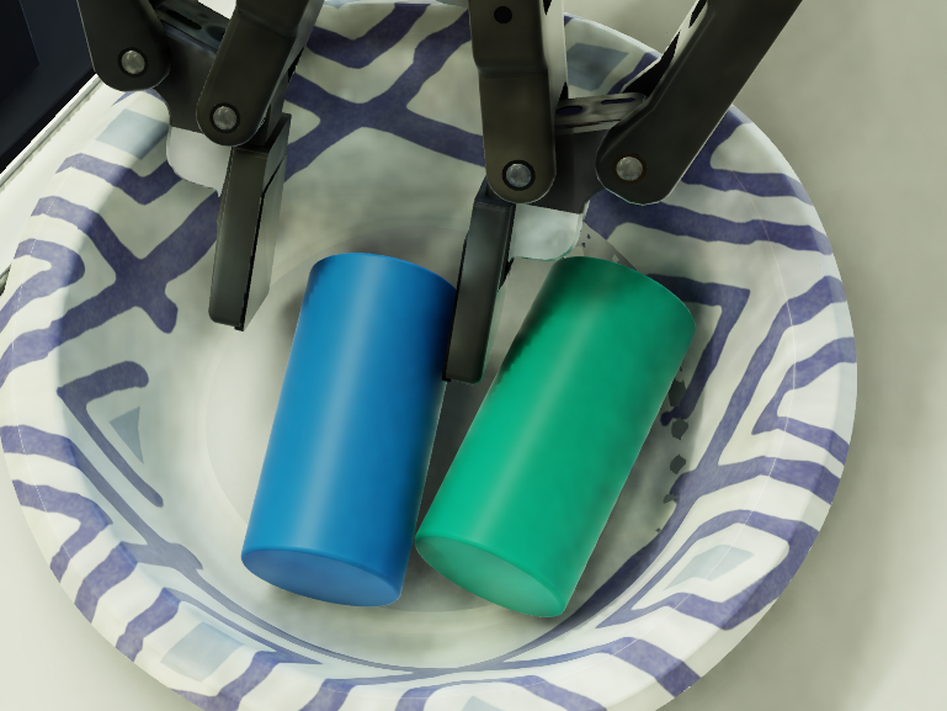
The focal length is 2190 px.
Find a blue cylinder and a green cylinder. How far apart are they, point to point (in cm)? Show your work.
Blue cylinder: at (374, 430), depth ≈ 39.8 cm
Green cylinder: at (608, 320), depth ≈ 40.2 cm
Gap in the image plane ≈ 4.8 cm
Depth gap = 40.2 - 39.8 = 0.4 cm
Total distance = √(gap in the image plane² + depth gap²) = √(4.8² + 0.4²) = 4.8 cm
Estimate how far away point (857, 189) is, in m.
0.443
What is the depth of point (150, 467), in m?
0.425
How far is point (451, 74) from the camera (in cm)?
42.8
